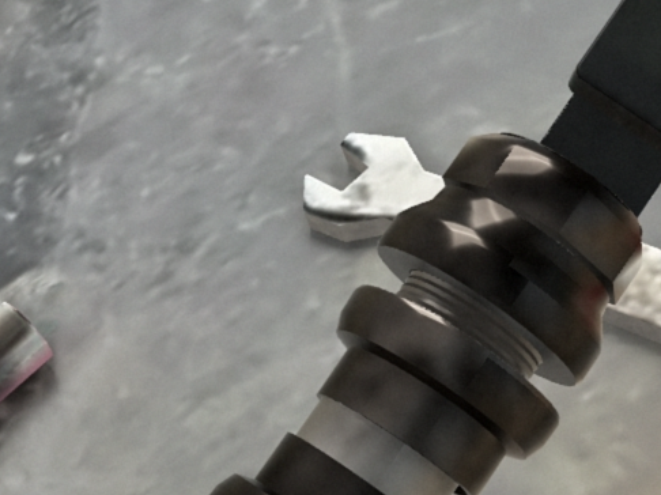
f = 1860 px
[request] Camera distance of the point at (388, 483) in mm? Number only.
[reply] 277
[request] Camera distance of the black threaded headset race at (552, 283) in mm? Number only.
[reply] 277
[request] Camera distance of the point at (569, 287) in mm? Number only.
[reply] 280
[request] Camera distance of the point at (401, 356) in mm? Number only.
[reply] 277
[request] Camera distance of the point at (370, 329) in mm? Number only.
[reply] 281
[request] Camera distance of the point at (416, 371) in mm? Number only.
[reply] 277
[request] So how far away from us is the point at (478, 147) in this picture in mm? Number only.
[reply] 292
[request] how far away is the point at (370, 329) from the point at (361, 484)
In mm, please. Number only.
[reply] 24
